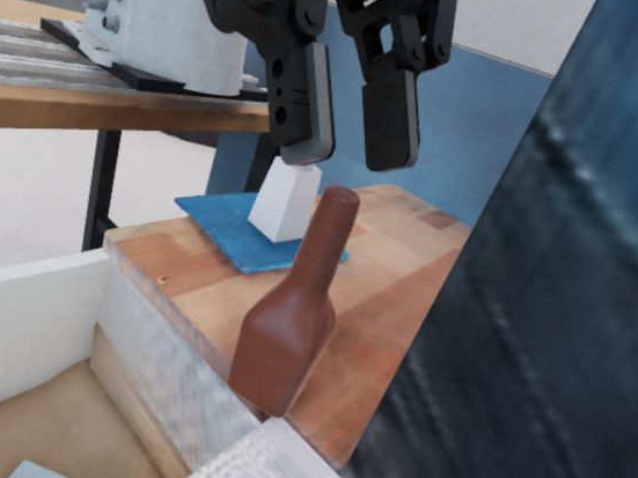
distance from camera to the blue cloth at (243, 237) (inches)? 12.4
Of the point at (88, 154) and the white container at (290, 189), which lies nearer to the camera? white container at (290, 189)
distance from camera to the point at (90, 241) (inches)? 39.8
